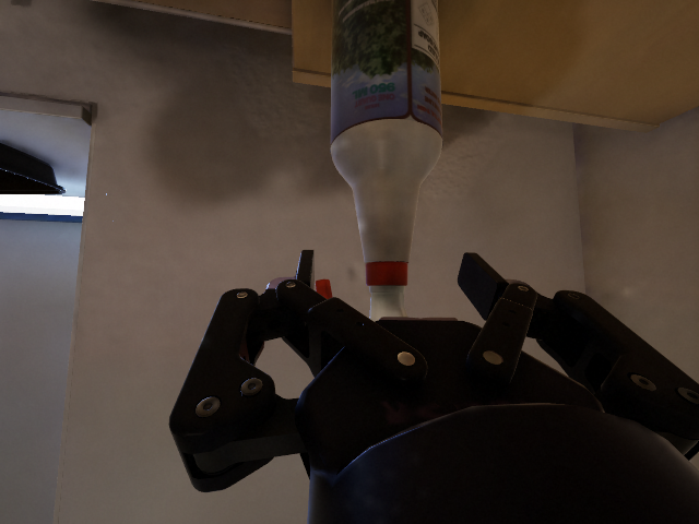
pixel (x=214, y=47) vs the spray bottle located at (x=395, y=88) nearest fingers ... spray bottle located at (x=395, y=88)
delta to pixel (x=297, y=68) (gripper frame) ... 0.070 m to the left, then 0.129 m up, then 0.227 m forward
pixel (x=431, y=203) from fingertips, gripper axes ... 0.128 m to the right, then 0.046 m down, then 0.285 m forward
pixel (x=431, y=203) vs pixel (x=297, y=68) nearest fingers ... pixel (x=297, y=68)
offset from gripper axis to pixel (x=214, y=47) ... 0.200 m to the left, then 0.170 m up
